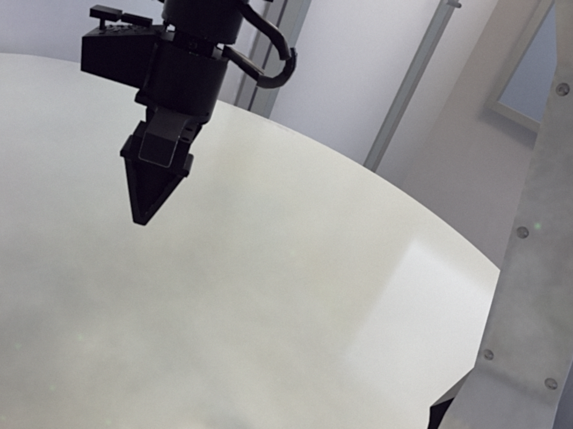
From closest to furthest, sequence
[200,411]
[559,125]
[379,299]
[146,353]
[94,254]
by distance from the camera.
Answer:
[559,125]
[200,411]
[146,353]
[94,254]
[379,299]

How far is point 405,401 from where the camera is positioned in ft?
1.70

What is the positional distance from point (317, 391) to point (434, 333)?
0.21 metres

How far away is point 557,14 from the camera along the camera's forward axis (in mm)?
214

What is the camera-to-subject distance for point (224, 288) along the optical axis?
569 mm

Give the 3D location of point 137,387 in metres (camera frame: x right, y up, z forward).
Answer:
(-0.118, -0.137, 0.424)

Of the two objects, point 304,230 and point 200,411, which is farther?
point 304,230

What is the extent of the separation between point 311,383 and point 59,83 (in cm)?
65.4

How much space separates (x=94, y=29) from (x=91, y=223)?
251mm

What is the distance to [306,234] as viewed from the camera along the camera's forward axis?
0.73 metres

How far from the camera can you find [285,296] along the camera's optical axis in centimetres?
59.5

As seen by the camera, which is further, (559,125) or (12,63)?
(12,63)

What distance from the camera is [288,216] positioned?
75.8 centimetres

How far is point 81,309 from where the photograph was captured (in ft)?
1.55

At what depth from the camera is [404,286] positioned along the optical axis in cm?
70.5

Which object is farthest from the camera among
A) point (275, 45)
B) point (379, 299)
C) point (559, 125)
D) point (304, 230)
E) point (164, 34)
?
point (304, 230)

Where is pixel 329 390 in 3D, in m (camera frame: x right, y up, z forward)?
(0.040, -0.163, 0.496)

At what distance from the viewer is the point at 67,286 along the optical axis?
491 millimetres

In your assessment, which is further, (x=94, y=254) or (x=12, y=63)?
(x=12, y=63)

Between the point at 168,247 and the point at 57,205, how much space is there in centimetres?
13.0

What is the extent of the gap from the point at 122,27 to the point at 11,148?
13.46 inches

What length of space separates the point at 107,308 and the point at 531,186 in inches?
14.93

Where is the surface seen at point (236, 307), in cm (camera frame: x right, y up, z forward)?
(-5.1, -9.5, 55.0)
